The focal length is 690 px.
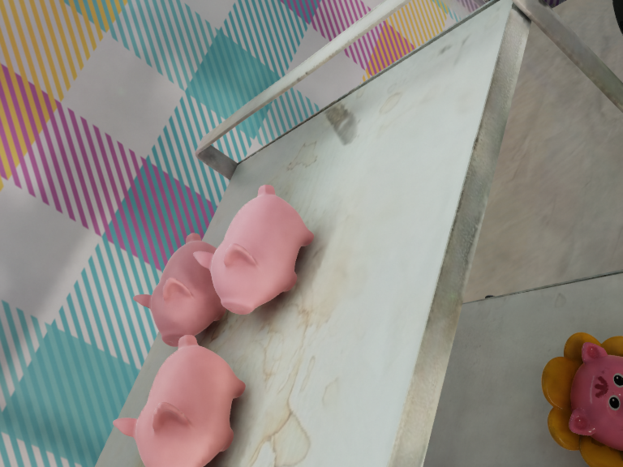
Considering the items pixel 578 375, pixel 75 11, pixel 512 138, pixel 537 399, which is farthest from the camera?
pixel 512 138

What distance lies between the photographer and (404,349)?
177mm

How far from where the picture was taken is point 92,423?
559mm

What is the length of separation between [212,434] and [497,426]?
206 millimetres

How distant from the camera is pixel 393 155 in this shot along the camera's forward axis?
0.794ft

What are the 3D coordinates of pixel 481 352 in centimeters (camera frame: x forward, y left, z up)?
(40.9, -10.1, -7.1)

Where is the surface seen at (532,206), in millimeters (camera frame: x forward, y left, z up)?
(703, -227, 28)

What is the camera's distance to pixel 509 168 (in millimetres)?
771

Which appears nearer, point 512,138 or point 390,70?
point 390,70

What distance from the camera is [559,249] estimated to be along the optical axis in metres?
0.64

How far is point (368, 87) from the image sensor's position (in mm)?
296

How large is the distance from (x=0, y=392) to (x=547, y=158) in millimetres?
565

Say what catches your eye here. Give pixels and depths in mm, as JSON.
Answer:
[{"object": "pink plastic toy", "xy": [190, 439], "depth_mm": 211}]

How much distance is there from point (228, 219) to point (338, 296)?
0.14 metres

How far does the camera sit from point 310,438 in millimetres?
188

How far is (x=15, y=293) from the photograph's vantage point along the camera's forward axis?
0.55m

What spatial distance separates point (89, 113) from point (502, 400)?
43.7 cm

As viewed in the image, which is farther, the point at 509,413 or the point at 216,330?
the point at 509,413
